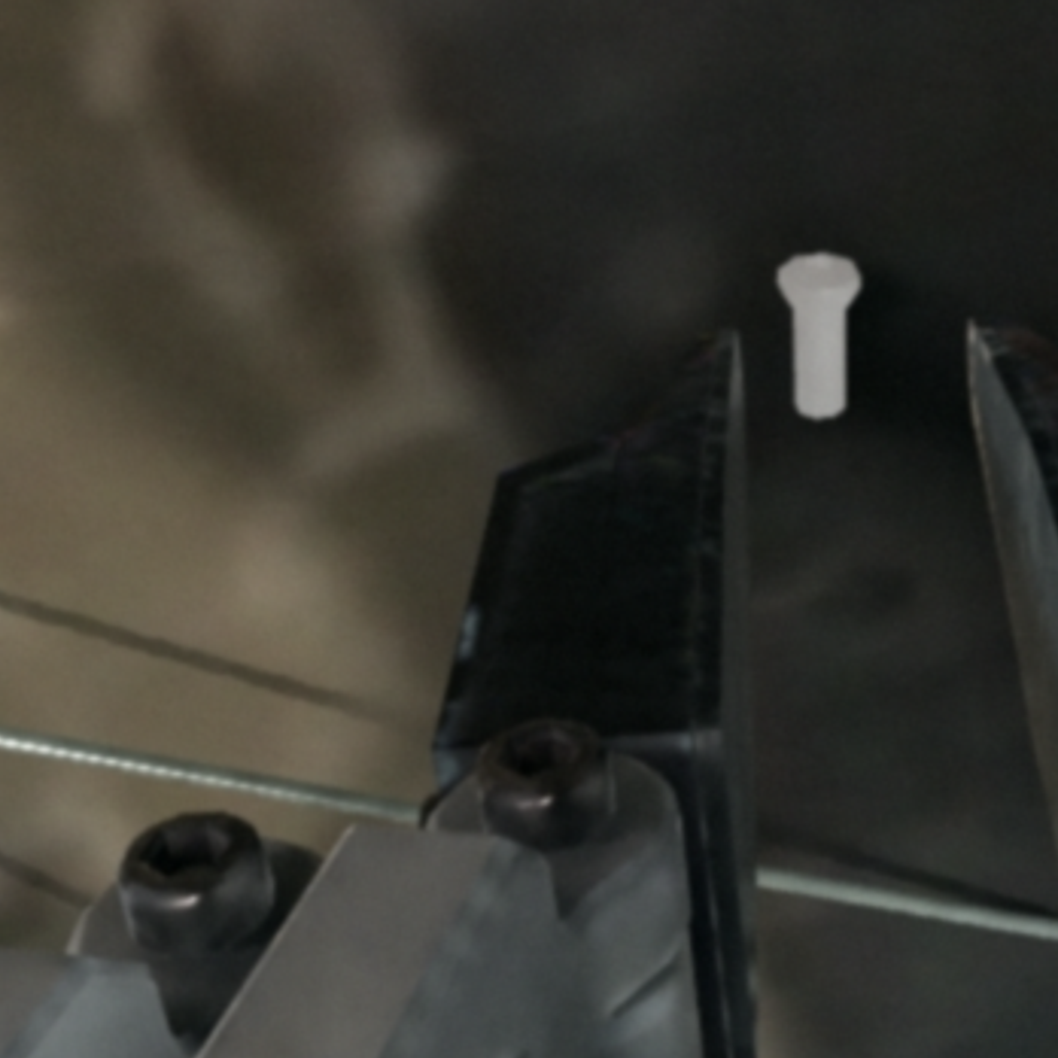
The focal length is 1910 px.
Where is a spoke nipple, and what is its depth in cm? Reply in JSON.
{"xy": [819, 320], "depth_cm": 14.1}
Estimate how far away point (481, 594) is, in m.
0.093
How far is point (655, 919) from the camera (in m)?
0.073
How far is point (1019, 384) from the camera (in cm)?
11.5
